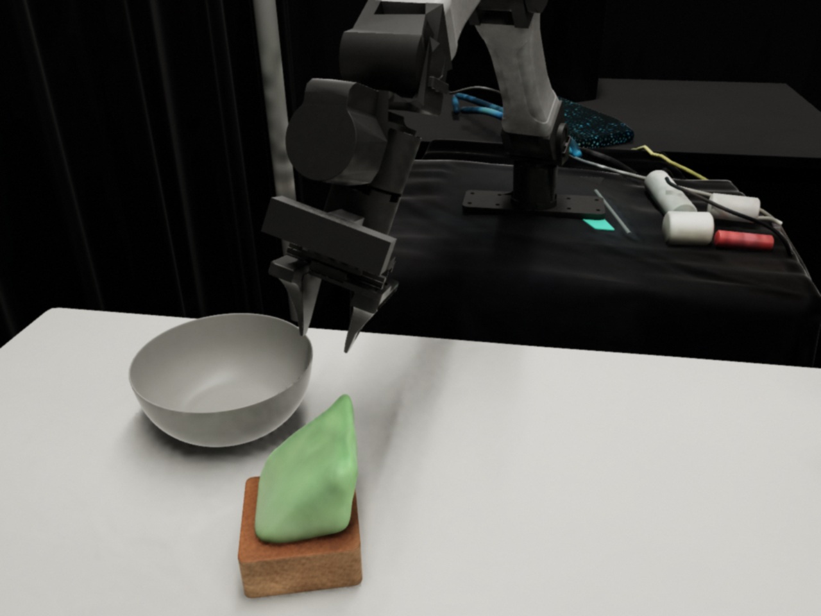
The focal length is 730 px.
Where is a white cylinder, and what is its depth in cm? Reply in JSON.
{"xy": [678, 234], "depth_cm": 93.5}
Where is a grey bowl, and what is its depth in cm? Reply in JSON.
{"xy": [175, 382], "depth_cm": 74.5}
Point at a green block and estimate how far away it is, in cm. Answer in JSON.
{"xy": [314, 496], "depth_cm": 51.5}
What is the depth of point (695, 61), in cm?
219.2
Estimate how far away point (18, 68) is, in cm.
110.4
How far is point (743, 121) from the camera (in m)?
1.776
